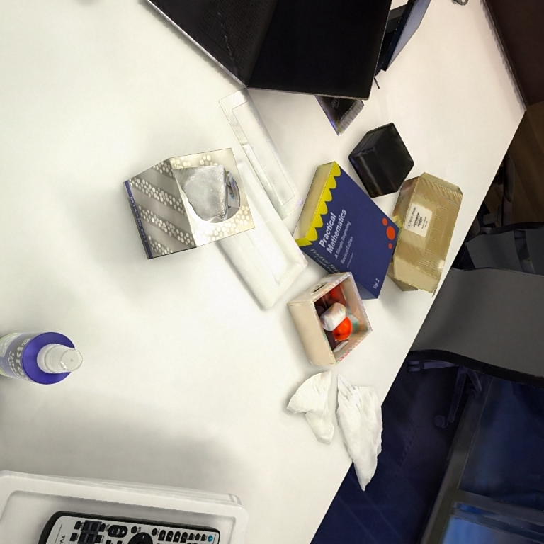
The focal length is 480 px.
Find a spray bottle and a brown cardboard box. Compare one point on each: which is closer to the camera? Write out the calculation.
Spray bottle: at (25, 361), depth ≈ 45.7 cm
Brown cardboard box: at (416, 219), depth ≈ 110.4 cm
Depths: 45.7 < 110.4
Closer to the camera: spray bottle
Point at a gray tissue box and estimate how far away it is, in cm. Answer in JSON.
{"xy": [207, 193], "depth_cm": 61.5}
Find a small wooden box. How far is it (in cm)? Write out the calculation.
Position in the image: (314, 341)
Edge pixels: (316, 282), (346, 356)
Size in the image = √((346 − 316)² + (356 − 282)²) = 80 px
True size ≈ 14.9 cm
Depth = focal length × true size ÷ size in the image = 480 × 14.9 ÷ 80 = 89.4 cm
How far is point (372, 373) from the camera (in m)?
1.04
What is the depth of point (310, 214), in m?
0.91
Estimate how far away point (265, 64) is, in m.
0.87
